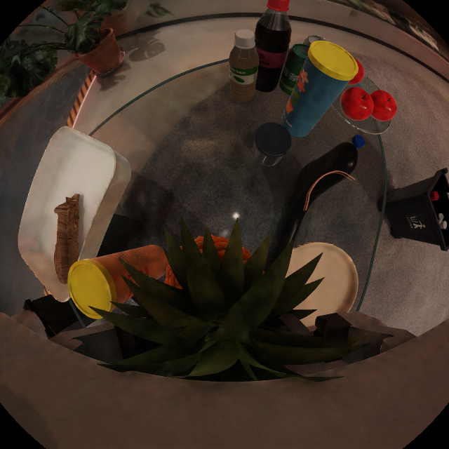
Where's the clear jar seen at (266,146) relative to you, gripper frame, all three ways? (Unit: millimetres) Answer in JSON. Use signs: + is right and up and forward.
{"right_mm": 54, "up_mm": 175, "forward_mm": 205}
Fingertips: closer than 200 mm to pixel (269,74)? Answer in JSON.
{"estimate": false}
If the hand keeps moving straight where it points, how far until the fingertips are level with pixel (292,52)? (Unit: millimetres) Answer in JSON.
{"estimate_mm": 158}
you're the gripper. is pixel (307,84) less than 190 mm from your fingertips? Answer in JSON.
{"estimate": false}
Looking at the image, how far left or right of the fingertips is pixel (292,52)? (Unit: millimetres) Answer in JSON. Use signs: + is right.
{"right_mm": 109}
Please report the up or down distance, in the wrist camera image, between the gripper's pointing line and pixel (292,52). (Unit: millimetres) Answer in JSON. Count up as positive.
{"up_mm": 355}
